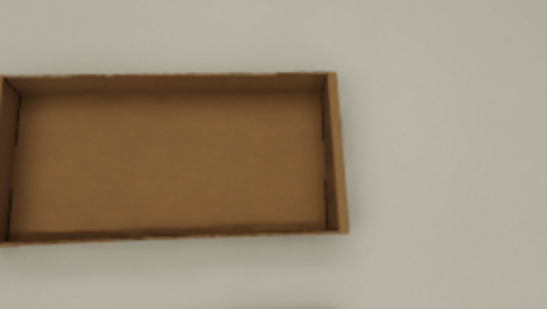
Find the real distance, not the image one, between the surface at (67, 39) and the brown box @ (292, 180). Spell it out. twenty-one centimetres
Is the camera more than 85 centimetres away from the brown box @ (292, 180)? no
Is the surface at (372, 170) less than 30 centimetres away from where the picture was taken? no
